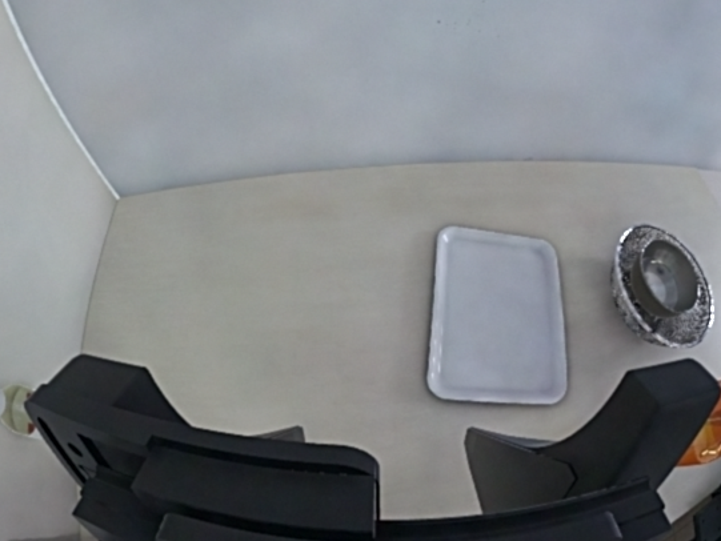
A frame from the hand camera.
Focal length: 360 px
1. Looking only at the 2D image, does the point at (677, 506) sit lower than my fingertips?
Yes.
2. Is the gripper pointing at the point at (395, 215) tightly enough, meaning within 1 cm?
no
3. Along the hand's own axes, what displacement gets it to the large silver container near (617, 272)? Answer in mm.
The TCP reaches the large silver container near (617, 272) after a tool-frame translation of 329 mm to the right, 54 mm down and 288 mm forward.
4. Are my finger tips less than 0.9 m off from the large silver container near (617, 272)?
yes
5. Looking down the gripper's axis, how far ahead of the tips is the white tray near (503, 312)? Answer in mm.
Estimated 309 mm.
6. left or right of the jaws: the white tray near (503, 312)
The answer is right.
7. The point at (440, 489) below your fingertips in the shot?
Yes.
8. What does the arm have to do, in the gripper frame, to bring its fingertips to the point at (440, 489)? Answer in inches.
The fingertips will meet the point at (440, 489) after a gripper-frame move of 2.5 in to the right, 10.4 in down and 5.0 in forward.
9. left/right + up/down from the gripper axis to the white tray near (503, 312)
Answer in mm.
Aligning the claw with the white tray near (503, 312) in gripper coordinates takes 164 mm to the right and 121 mm down.
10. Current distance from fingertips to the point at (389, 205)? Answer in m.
About 0.448 m from the point at (389, 205).
